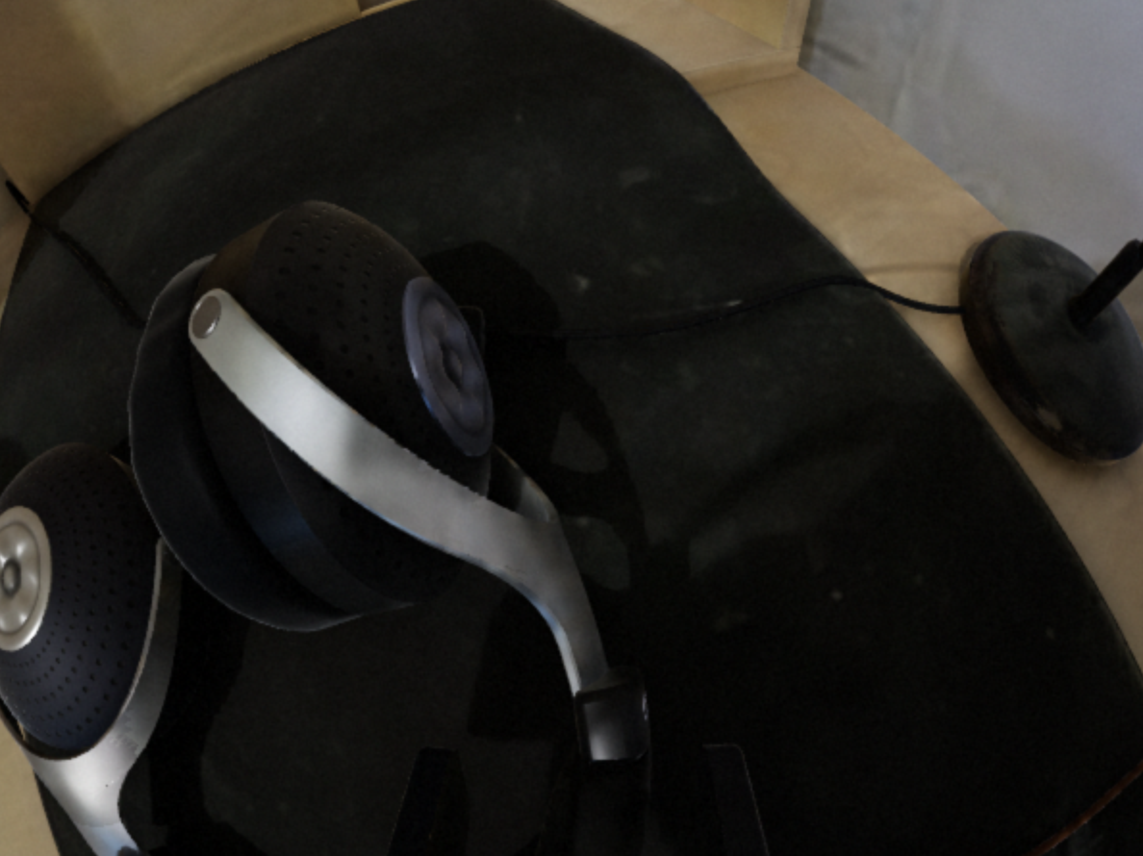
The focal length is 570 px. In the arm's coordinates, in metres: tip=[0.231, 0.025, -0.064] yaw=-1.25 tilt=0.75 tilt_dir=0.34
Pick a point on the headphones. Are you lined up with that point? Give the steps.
Headphones: pixel (268, 464)
Where the gripper would land if lowered vertically: (583, 759)
Offset right in the image ≈ -0.051 m
Offset up in the image ≈ 0.049 m
Image right, in the arm's axes = (cos(yaw), sin(yaw)) = (cos(-1.25), sin(-1.25)) = (0.315, -0.949)
Image up, in the arm's axes = (-sin(yaw), cos(yaw)) = (0.949, 0.315)
Move = offset right × image right + offset up × image up = -0.051 × (0.315, -0.949) + 0.049 × (0.949, 0.315) = (0.030, 0.064) m
Target = tip + move = (0.231, 0.025) + (0.030, 0.064) = (0.261, 0.089) m
Length of the move = √(0.030² + 0.064²) = 0.071 m
Lined up (within 0.02 m)? 0.071 ≥ 0.02, so no
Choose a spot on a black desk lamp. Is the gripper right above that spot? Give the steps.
Black desk lamp: pixel (1053, 347)
Where the gripper would land if lowered vertically: (583, 759)
Offset right in the image ≈ 0.191 m
Offset up in the image ≈ 0.123 m
Image right, in the arm's axes = (cos(yaw), sin(yaw)) = (cos(-1.25), sin(-1.25)) = (0.315, -0.949)
Image up, in the arm's axes = (-sin(yaw), cos(yaw)) = (0.949, 0.315)
Move = offset right × image right + offset up × image up = 0.191 × (0.315, -0.949) + 0.123 × (0.949, 0.315) = (0.177, -0.143) m
Target = tip + move = (0.231, 0.025) + (0.177, -0.143) = (0.408, -0.118) m
Length of the move = √(0.177² + (-0.143)²) = 0.228 m
Lined up (within 0.02 m)? 0.228 ≥ 0.02, so no
